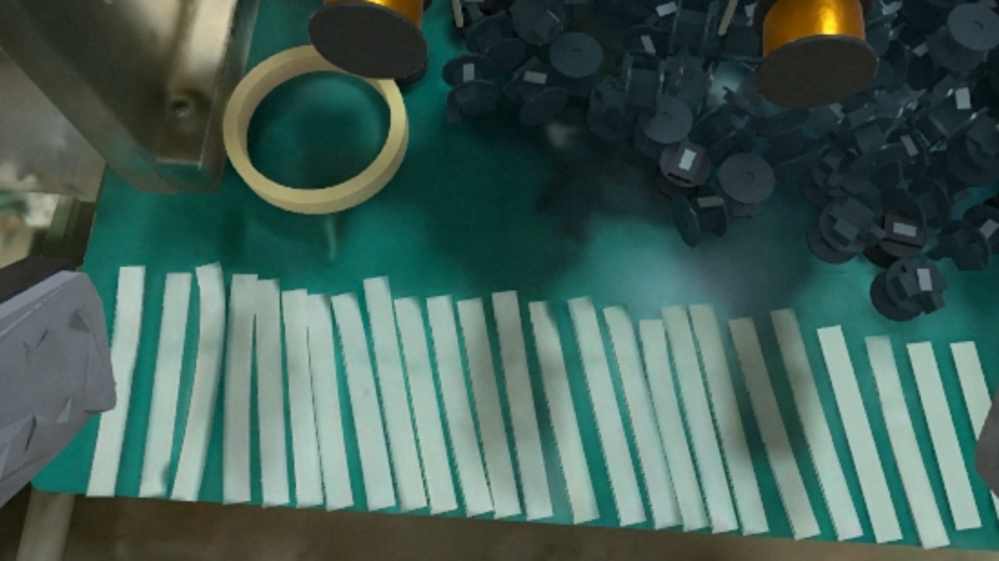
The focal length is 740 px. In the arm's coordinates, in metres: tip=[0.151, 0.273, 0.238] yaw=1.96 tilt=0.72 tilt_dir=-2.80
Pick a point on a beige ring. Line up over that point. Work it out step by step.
Beige ring: at (235, 142)
Where the gripper would land: (524, 504)
Gap right in the picture ~ -0.176 m
Gap up in the picture ~ 0.185 m
Picture right, in the arm's axes = (cos(yaw), sin(yaw)) = (cos(1.96), sin(1.96)) = (-0.379, 0.925)
Picture up, in the arm's axes = (-sin(yaw), cos(yaw)) = (-0.925, -0.379)
Move = gap right * picture right + gap up * picture up = -0.176 * (-0.379, 0.925) + 0.185 * (-0.925, -0.379) = (-0.104, -0.233) m
New position = tip + move = (0.151, 0.273) + (-0.104, -0.233) = (0.047, 0.040) m
Distance to move = sqrt((-0.104)**2 + (-0.233)**2) = 0.255 m
Lined up to begin with (within 0.02 m)? 0.255 >= 0.02, so no
